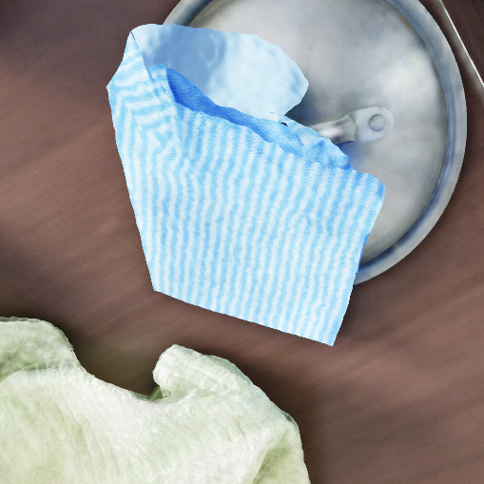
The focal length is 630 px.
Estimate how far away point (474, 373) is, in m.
0.408
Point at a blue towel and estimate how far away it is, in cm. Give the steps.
Location: (294, 262)
Edge pixels: (116, 133), (375, 220)
Span in the image = √((375 - 116)² + (220 - 133)²) = 273 px
Actual span ≈ 14.6 cm
Distance = focal length · actual span / span in the image = 630 · 14.6 / 273 = 33.7 cm
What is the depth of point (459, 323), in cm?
39.9
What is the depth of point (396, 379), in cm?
41.5
